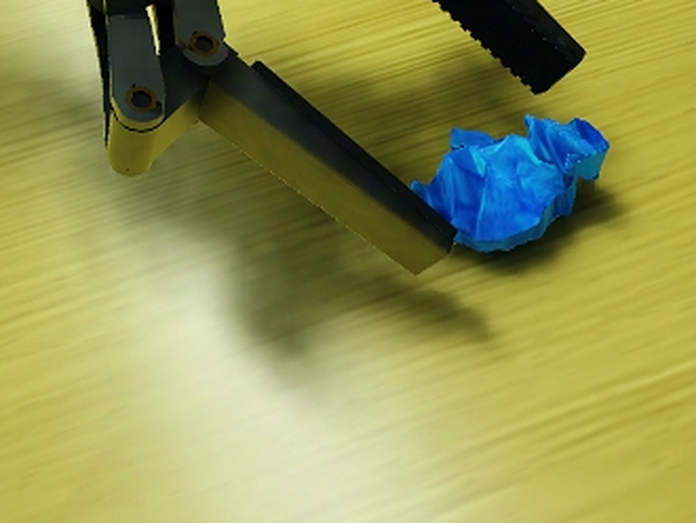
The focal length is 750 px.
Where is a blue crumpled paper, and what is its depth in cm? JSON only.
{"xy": [475, 184], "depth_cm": 21.1}
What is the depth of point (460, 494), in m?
0.17
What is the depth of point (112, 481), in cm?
18.5
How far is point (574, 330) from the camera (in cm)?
19.8
